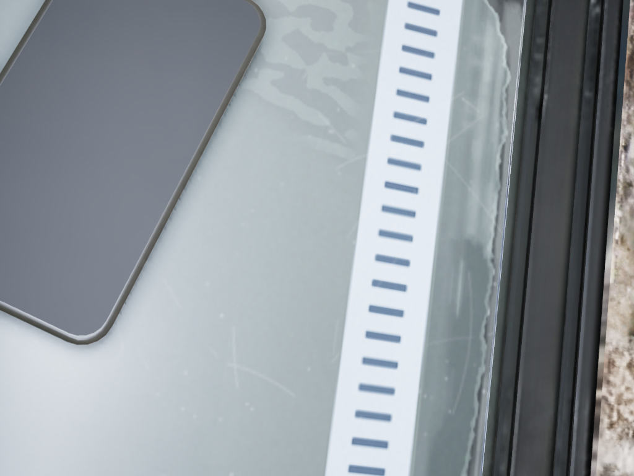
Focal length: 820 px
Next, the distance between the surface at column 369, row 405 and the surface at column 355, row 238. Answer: Straight-line distance, the surface at column 369, row 405 to the surface at column 355, row 238: 0.071 m.
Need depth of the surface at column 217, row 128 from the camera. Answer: The scene depth at the surface at column 217, row 128 is 0.343 m.
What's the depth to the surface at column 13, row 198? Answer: The camera sees the surface at column 13, row 198 at a depth of 0.306 m.
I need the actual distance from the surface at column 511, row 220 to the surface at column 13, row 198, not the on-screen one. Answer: Between the surface at column 511, row 220 and the surface at column 13, row 198, the distance is 0.217 m.
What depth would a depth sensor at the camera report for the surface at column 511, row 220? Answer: Relative to the camera, the surface at column 511, row 220 sits at a depth of 0.382 m.
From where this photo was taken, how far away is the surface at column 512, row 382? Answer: In camera coordinates, the surface at column 512, row 382 has a depth of 0.377 m.
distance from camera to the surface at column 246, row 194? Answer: The surface at column 246, row 194 is at a depth of 0.342 m.
